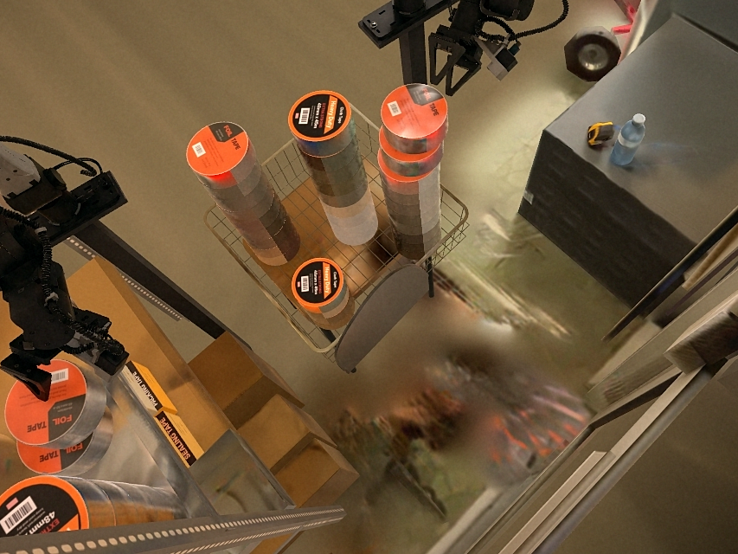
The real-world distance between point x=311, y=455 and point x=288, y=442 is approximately seven centimetres.
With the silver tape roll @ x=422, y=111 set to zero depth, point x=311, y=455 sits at forty-eight centimetres.
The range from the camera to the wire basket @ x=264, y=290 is one hundred thirty-eight centimetres.
